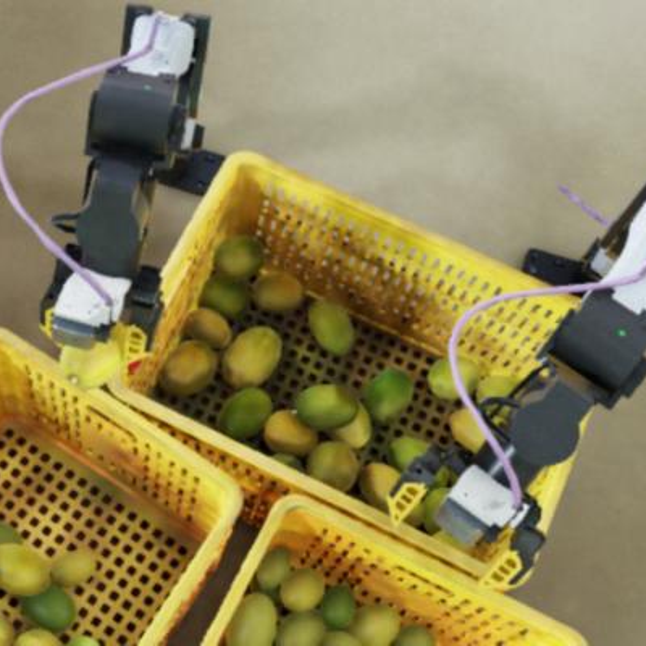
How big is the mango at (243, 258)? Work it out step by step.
True size: about 7.2 cm
Edges: (211, 258), (266, 258)
Size in the image = 266 - 211 = 55 px
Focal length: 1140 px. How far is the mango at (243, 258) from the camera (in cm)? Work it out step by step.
Depth = focal length * true size / size in the image = 1140 * 7.2 / 55 = 149.2 cm
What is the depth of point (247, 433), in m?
1.445
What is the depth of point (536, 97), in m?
1.720
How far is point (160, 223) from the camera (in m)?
1.609
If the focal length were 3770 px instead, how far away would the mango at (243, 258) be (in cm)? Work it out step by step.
Depth = focal length * true size / size in the image = 3770 * 7.2 / 55 = 493.5 cm
